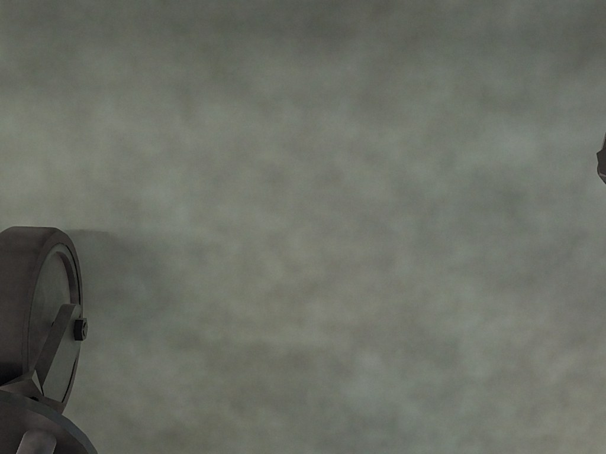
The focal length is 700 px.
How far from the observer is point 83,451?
0.435 meters

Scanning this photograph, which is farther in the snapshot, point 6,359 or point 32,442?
point 6,359

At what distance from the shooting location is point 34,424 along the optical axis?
42.1 cm

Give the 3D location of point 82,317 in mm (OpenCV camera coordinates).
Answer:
(-220, 90, 697)

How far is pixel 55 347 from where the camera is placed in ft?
1.841

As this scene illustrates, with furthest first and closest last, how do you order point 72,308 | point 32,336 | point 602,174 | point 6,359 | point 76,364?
point 76,364
point 72,308
point 32,336
point 6,359
point 602,174

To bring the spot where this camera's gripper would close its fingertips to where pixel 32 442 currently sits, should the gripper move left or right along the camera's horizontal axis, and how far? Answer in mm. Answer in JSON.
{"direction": "left", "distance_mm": 156}

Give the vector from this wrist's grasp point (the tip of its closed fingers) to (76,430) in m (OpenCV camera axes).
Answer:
(-0.136, 0.144, 0.346)

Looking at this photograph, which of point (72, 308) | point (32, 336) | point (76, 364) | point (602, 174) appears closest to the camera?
point (602, 174)

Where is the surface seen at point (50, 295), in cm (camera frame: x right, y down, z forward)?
(-21.7, 5.9, 60.0)

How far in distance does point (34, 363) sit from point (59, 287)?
80 mm

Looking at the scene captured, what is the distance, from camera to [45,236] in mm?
583

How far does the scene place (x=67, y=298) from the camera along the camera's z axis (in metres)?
0.663

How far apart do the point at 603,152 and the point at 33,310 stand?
545 mm

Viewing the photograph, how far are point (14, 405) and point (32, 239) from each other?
19.3 cm

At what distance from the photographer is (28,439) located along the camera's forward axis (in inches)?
16.42

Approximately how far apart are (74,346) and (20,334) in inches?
3.34

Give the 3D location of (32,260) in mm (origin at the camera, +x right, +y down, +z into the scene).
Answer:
(-214, 27, 553)

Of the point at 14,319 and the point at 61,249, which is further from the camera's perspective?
the point at 61,249

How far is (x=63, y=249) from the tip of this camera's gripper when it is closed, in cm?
58.4

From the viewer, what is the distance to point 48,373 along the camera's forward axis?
537 millimetres

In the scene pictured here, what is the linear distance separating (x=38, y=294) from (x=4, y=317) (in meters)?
0.052

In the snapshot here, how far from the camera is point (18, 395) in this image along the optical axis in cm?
41.8

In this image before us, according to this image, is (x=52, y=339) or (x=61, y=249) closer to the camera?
(x=52, y=339)

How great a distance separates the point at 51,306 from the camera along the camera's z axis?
0.606 meters

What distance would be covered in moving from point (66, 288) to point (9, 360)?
0.140 m
